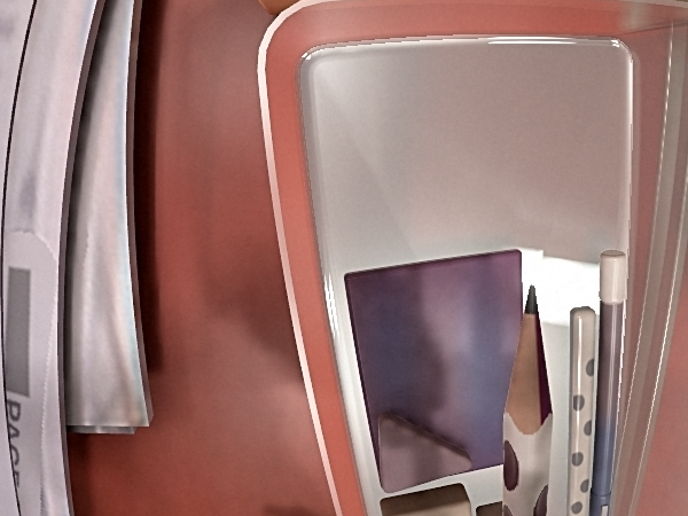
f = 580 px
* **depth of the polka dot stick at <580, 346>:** 13.2 cm
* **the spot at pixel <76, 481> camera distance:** 14.5 cm
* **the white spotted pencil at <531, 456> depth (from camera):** 7.8 cm
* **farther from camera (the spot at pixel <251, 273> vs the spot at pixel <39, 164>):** the spot at pixel <251, 273>
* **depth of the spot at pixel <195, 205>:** 12.7 cm
